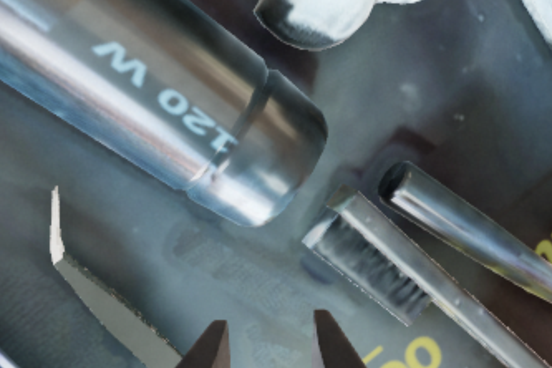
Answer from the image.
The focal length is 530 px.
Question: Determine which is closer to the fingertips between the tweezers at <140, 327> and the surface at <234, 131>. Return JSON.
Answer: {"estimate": "surface at <234, 131>"}

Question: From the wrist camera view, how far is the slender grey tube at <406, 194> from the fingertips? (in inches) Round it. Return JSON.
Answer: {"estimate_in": 3}

